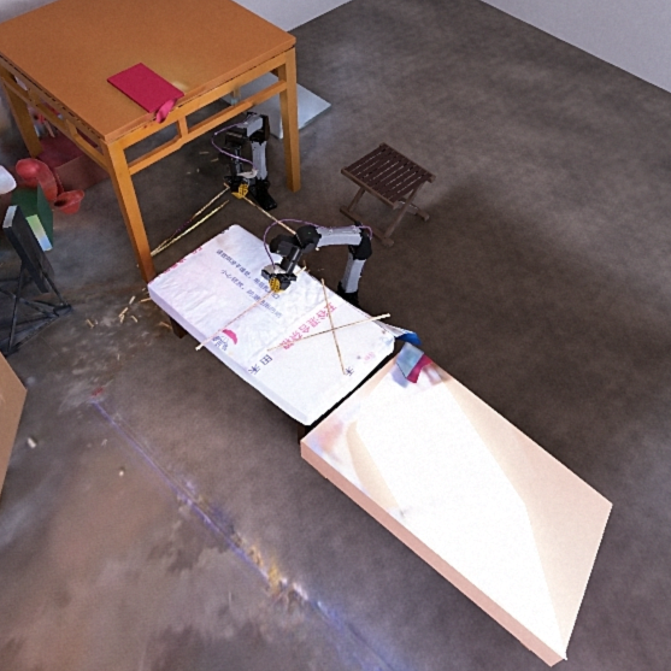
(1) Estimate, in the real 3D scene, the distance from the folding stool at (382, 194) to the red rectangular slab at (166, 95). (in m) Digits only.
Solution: 1.00
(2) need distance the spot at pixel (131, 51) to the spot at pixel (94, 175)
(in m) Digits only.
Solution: 0.84
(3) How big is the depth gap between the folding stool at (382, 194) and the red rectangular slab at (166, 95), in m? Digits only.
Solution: 0.51
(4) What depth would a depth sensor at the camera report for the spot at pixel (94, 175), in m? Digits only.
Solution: 3.25
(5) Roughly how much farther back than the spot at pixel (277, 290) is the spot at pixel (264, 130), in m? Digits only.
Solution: 0.43
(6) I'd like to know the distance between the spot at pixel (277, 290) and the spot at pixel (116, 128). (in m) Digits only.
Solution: 0.80
